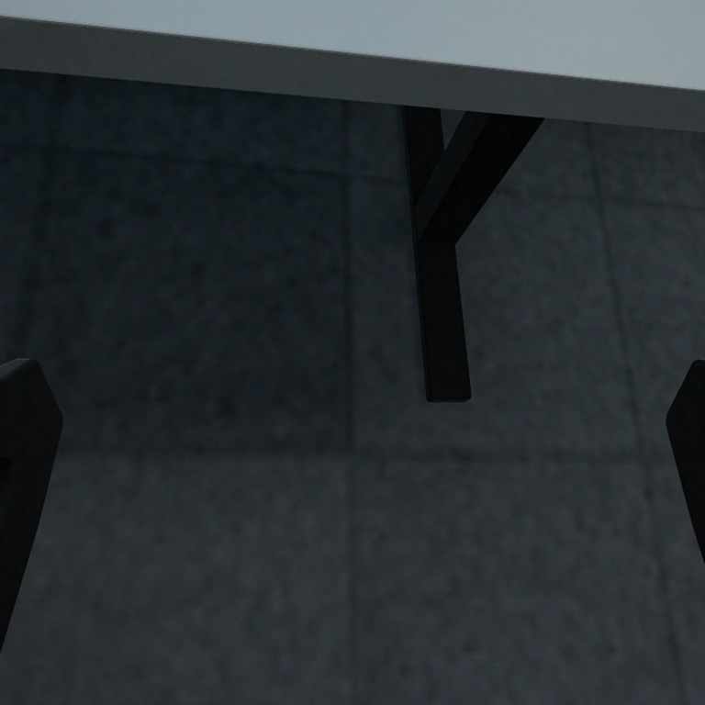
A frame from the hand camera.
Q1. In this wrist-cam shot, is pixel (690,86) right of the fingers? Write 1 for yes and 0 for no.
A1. 1

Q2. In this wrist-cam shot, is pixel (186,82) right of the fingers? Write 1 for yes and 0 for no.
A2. 0

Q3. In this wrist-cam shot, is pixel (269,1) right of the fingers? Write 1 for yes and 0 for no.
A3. 0

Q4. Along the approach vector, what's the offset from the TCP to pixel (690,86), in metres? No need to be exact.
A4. Close to 0.19 metres.

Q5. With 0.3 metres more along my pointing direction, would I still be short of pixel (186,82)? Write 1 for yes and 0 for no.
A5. 0

